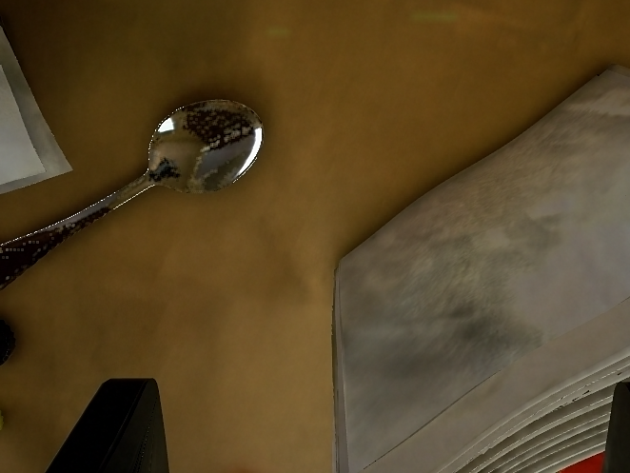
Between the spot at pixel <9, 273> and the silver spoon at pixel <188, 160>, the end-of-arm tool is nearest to the silver spoon.
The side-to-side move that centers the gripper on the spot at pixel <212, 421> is 8.9 centimeters left.
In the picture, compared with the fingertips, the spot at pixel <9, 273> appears higher.
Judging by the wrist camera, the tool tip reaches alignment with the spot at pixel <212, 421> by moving down.
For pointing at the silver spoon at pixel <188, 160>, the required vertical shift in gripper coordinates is down.
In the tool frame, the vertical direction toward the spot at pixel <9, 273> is down.
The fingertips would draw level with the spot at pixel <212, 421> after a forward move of 21.0 centimeters.
